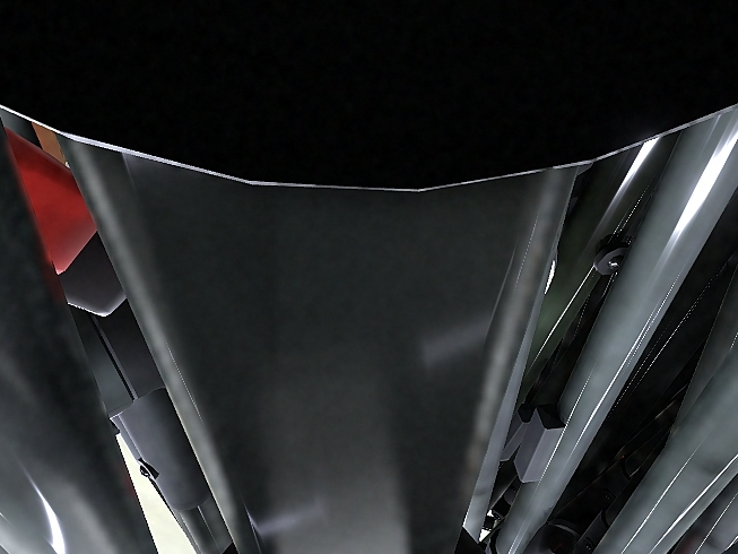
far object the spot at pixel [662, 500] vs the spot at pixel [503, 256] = spot at pixel [662, 500]
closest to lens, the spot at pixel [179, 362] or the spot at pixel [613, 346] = spot at pixel [179, 362]
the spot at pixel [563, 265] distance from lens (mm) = 189
